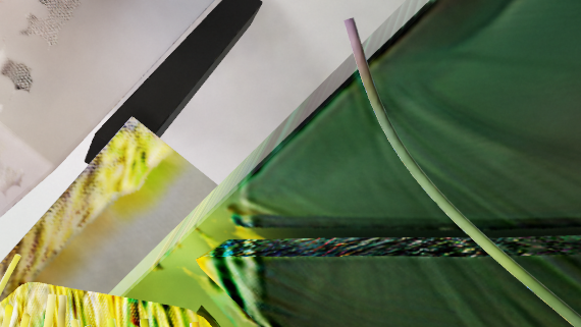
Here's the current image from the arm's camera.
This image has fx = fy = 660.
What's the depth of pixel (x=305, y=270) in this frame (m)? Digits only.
0.193

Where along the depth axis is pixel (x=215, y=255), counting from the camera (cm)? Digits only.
20.1

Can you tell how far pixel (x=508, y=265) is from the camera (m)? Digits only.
0.144

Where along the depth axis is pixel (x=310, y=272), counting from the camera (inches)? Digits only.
7.6

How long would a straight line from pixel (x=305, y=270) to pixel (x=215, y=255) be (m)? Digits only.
0.029

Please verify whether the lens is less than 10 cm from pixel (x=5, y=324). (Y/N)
N

